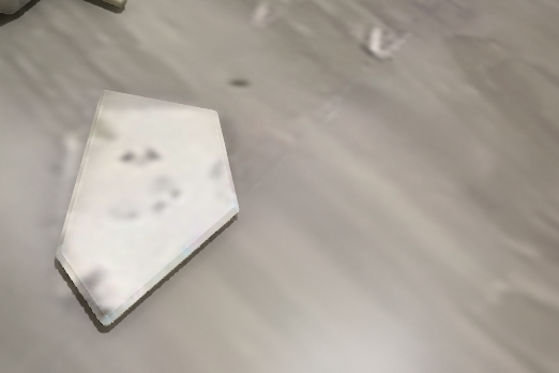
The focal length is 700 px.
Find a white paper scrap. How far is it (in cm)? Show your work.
Location: (175, 189)
Edges: (72, 193), (214, 233)
Span in pixels = √((214 − 72)² + (233 − 193)²) = 148 px
Actual span ≈ 3.6 cm
Distance from the camera = focal length × actual span ÷ span in pixels = 700 × 3.6 ÷ 148 = 17.0 cm
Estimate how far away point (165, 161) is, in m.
0.180
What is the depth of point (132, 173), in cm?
17.7
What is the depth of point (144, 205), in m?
0.171
